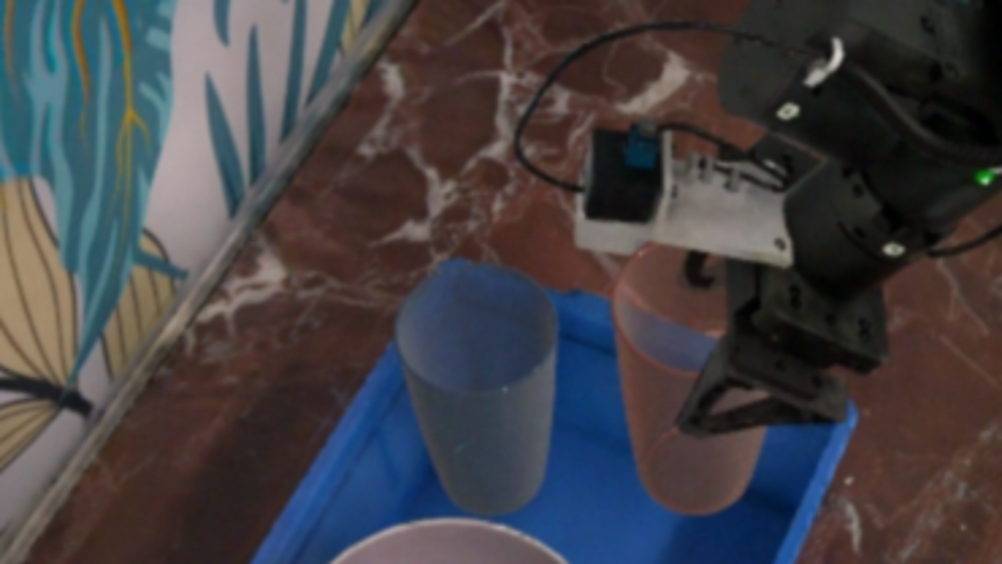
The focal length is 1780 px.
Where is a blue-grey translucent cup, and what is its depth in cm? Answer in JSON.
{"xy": [499, 435], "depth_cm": 90.8}
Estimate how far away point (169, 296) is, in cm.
112.2
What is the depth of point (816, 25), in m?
0.649
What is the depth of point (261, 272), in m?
1.107
